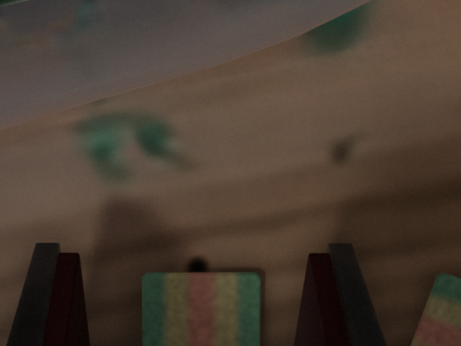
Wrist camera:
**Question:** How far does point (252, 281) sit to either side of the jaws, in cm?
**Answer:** right by 1.1 centimeters

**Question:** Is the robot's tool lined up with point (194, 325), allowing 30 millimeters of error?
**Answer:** yes

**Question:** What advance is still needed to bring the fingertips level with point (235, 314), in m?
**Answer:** 0.007 meters

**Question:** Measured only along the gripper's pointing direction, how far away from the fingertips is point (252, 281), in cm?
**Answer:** 1.0 centimeters

